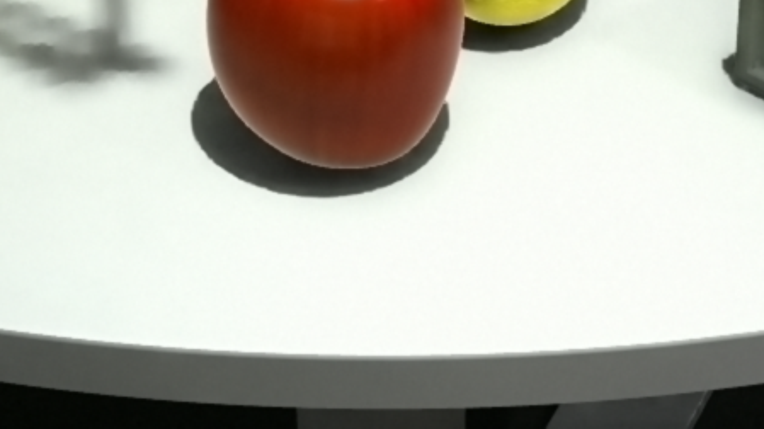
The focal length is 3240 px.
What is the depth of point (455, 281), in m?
0.913
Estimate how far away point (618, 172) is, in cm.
95.5
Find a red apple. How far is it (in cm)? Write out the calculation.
Position in the image: (283, 16)
Endpoints: (206, 31), (462, 31)
Span in the image = 462 − 206 = 256 px
Actual span ≈ 7.4 cm
Distance from the camera = focal length × actual span / span in the image = 3240 × 7.4 / 256 = 93.7 cm
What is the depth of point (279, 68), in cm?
92.1
